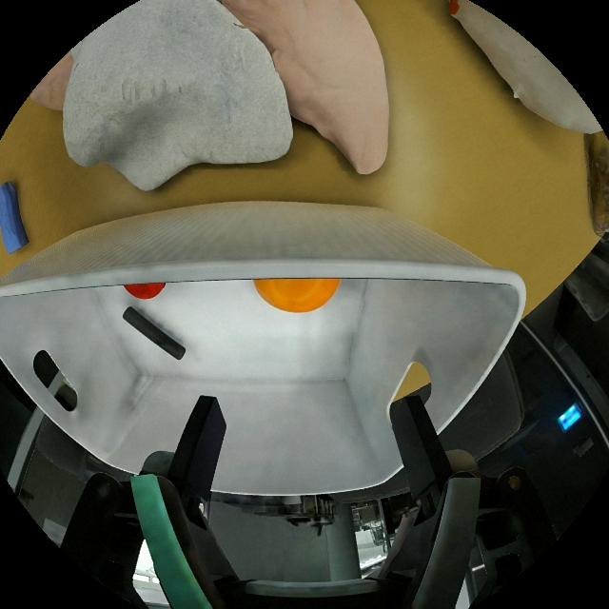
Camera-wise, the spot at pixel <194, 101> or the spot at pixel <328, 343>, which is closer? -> The spot at pixel <194, 101>
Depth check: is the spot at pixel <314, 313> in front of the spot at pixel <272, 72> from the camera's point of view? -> No
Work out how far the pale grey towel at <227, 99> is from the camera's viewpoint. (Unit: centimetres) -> 11.5 cm
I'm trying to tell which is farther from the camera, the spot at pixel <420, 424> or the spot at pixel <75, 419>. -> The spot at pixel <75, 419>
